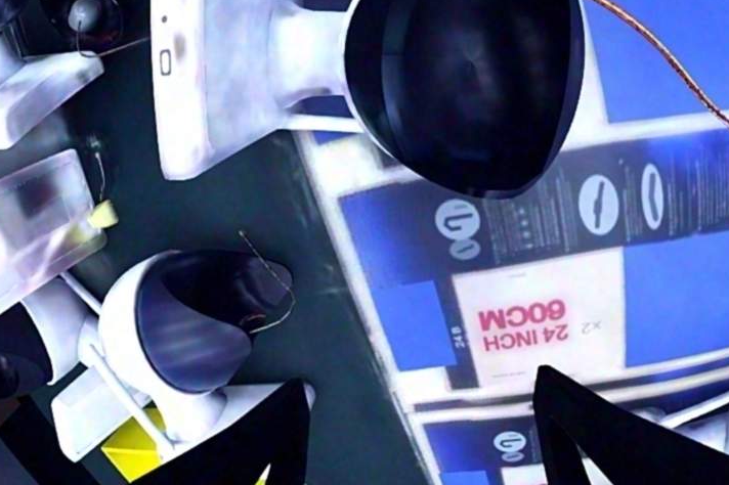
[request] Which side would I find the housing at pixel x=462, y=95 on relative to my fingers, left or right? Answer in a sentence.
[reply] In the photo, the housing at pixel x=462, y=95 is found to the right of the gripper.
[request] How far off is the point at x=202, y=12 from the fingertips in each gripper direction? Answer in a sentence.
[reply] The fingertips will meet the point at x=202, y=12 after a gripper-frame move of 82 millimetres left, 109 millimetres up and 81 millimetres forward.
[request] How far in front of the tool tip does the housing at pixel x=462, y=95 sit along the gripper's pointing direction, ignoring sideways offset? Answer in a sentence.
[reply] For the fingertips to be even with the housing at pixel x=462, y=95, the arm must advance 99 millimetres.
